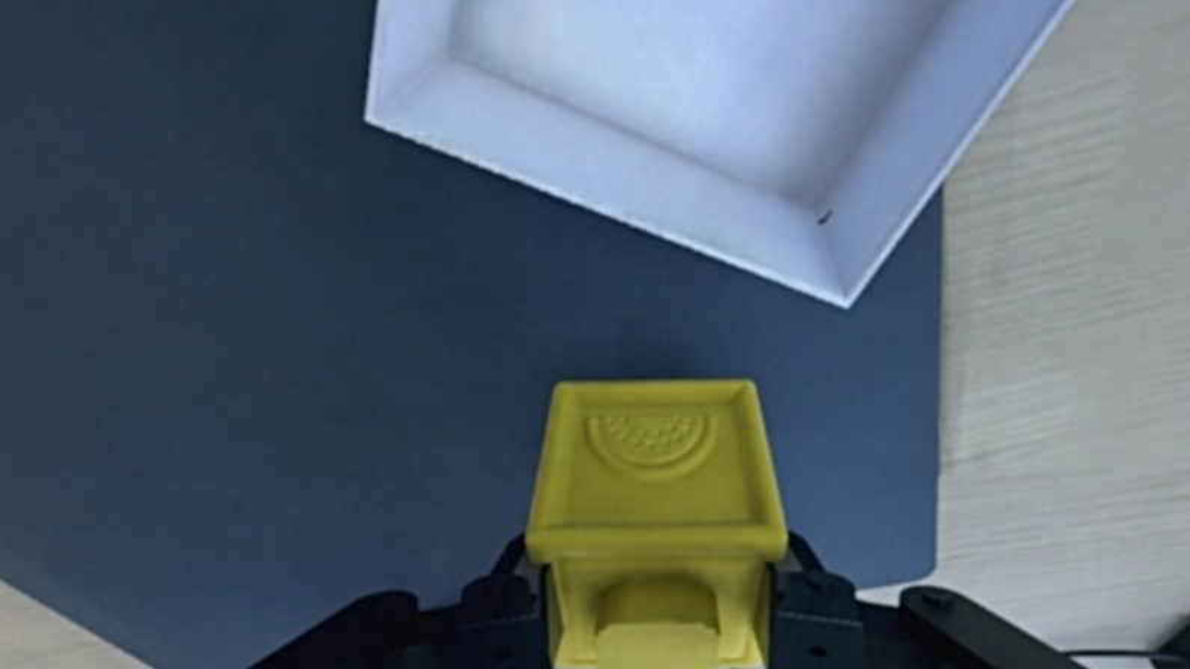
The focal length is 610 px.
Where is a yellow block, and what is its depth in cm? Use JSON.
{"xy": [615, 470], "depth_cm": 13.6}
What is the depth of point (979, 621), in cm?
9.7
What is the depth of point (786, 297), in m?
0.177
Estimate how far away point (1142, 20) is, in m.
0.133
